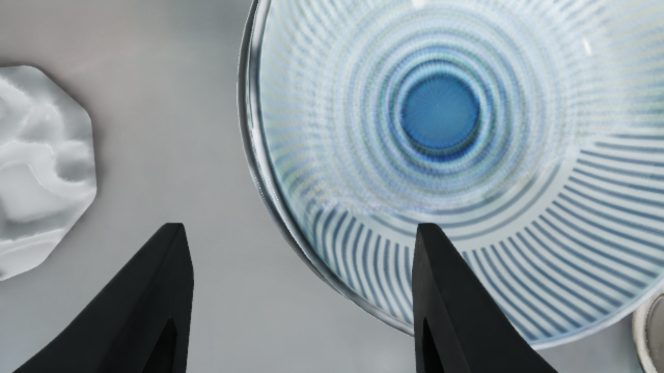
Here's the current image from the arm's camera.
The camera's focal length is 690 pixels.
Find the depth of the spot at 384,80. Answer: Around 10.0 inches.
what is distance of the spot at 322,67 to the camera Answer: Depth: 9.5 inches.
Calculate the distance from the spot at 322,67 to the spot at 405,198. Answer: 2.2 inches or so.
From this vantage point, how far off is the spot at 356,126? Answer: About 9.8 inches from the camera.
